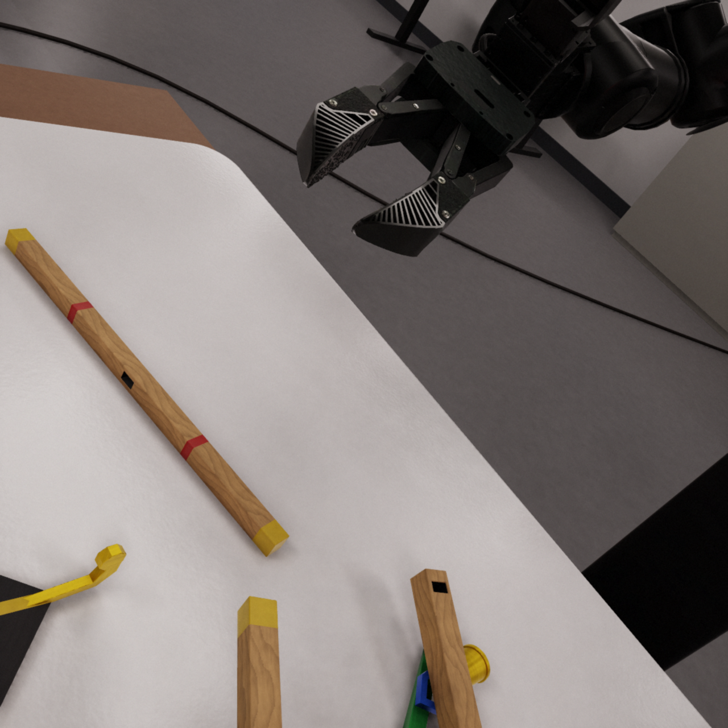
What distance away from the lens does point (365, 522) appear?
1.528 ft

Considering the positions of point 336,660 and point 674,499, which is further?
point 674,499

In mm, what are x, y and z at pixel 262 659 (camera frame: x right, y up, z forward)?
(-40, -116, 277)

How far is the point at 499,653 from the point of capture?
0.44 m

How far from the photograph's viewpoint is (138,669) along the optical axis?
0.32 meters

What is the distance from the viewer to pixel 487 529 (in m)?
0.53

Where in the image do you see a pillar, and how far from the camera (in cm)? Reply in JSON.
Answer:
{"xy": [441, 659], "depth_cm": 38.0}

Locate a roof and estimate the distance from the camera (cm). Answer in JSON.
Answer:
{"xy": [23, 609], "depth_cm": 30.9}

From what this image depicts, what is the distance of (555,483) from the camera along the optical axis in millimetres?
2104

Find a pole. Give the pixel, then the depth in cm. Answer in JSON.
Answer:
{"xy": [161, 406], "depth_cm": 42.8}

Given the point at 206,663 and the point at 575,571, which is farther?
the point at 575,571

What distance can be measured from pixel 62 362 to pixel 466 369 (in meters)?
1.96

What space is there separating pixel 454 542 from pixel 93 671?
0.851 feet

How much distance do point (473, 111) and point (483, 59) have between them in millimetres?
62

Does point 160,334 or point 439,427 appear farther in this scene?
point 439,427

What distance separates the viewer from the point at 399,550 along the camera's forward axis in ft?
1.52

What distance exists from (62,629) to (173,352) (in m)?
0.21

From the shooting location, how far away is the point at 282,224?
0.70 metres

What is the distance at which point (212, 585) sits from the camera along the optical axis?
0.37m

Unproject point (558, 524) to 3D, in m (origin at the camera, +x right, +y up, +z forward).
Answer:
(0.542, -0.447, 1.964)
